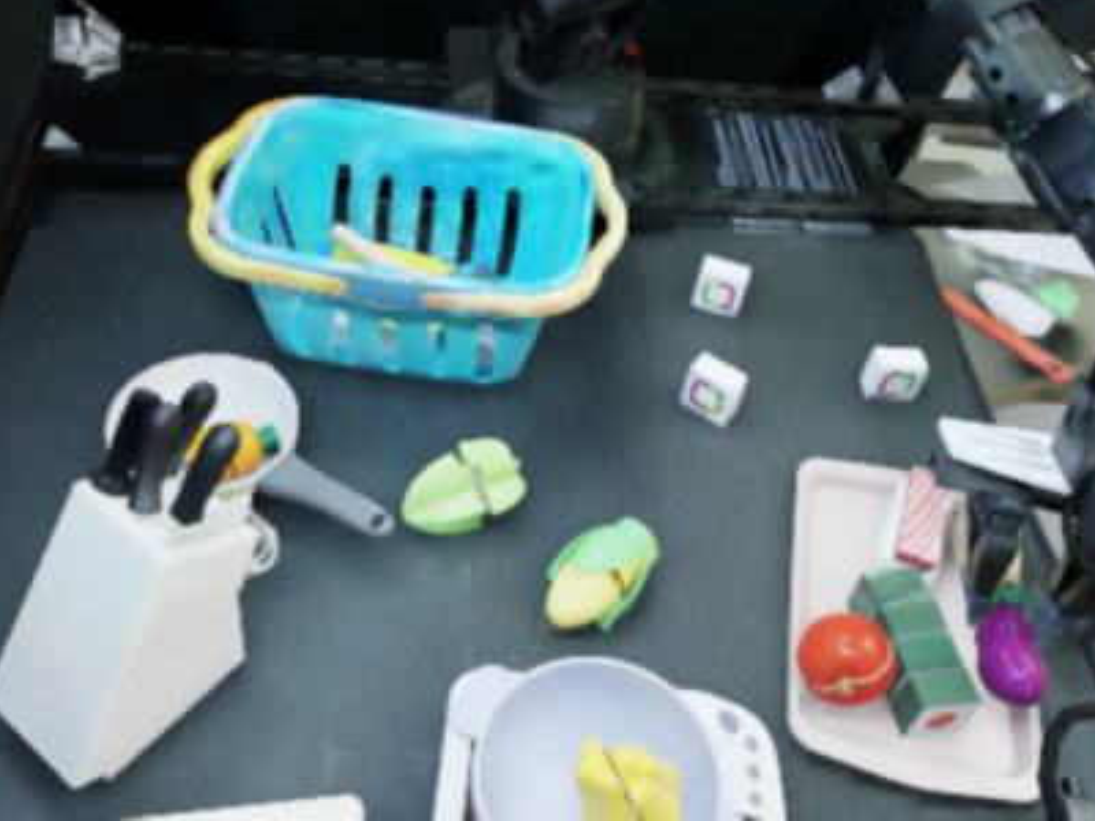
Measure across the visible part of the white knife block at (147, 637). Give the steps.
Physical span ≈ 11.6 cm
Edge pixels: (30, 587), (229, 672)
Span in the image = sqrt((229 - 30)^2 + (672 - 587)^2) = 216 px
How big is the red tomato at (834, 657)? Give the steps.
Physical span ≈ 5.0 cm
Edge pixels: (809, 683), (871, 621)
Span in the image = sqrt((871 - 809)^2 + (683 - 621)^2) = 88 px
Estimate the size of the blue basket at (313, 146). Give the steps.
Physical span ≈ 26.9 cm
Edge pixels: (192, 210), (604, 269)
Span in the image = sqrt((604 - 192)^2 + (269 - 210)^2) = 416 px
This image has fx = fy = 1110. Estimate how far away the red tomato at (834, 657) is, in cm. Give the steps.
Distance from the camera = focal length * physical span / span in the image = 1110 * 5.0 / 88 = 63.1 cm
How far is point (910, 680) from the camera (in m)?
0.631
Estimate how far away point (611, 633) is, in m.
0.673
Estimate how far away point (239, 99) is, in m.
1.019
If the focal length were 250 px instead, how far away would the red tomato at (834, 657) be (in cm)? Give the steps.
Distance from the camera = focal length * physical span / span in the image = 250 * 5.0 / 88 = 14.2 cm
